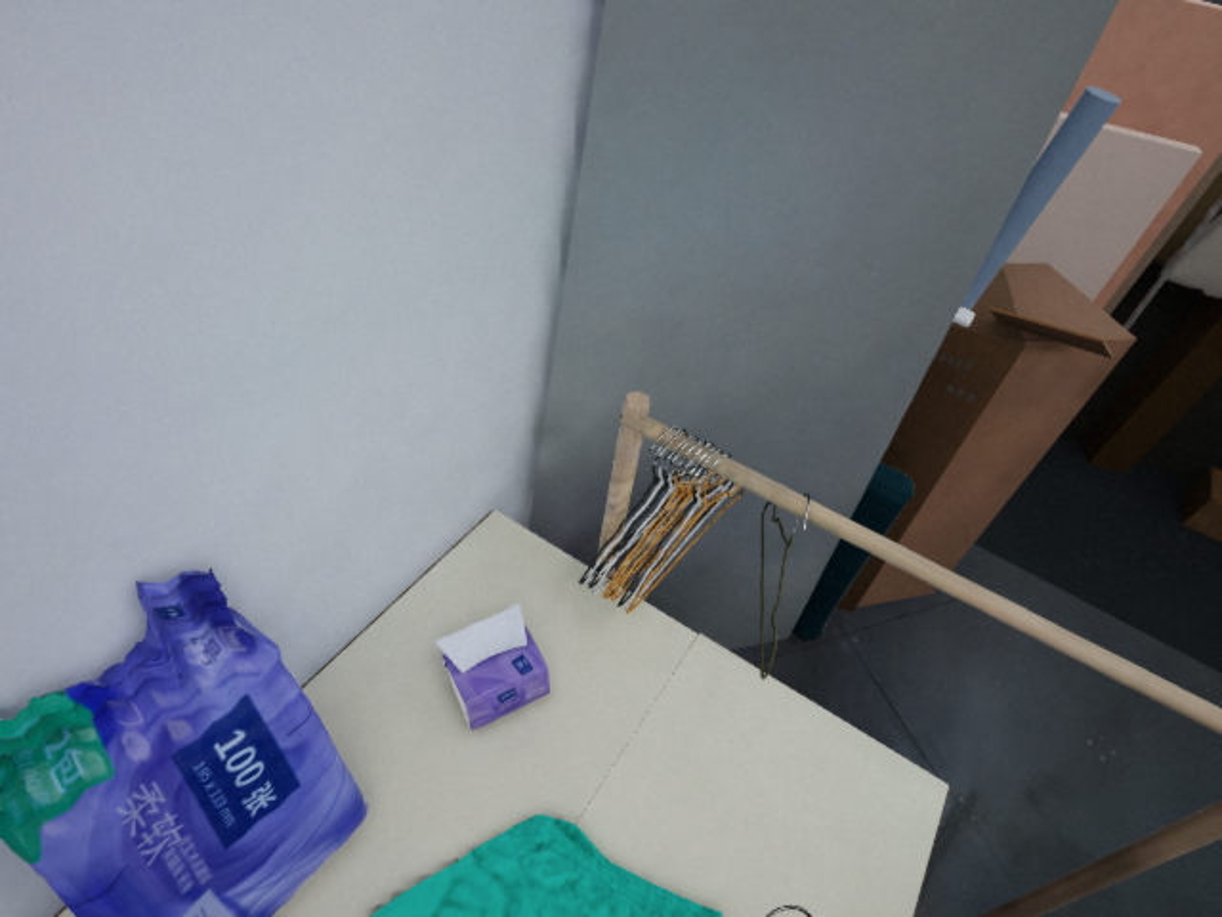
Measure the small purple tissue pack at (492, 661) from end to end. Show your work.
True size ~ 12.9 cm
Opposite edges: (475, 623), (514, 710)
Size in pixels = sqrt((514 - 475)**2 + (710 - 623)**2) = 95 px
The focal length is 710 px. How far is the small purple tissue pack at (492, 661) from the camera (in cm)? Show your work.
Distance = focal length * true size / size in pixels = 710 * 12.9 / 95 = 96.4 cm
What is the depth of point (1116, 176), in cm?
171.4
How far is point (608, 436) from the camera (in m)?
1.22
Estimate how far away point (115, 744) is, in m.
0.62
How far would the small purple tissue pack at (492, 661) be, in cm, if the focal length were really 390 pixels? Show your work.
Distance = focal length * true size / size in pixels = 390 * 12.9 / 95 = 53.0 cm
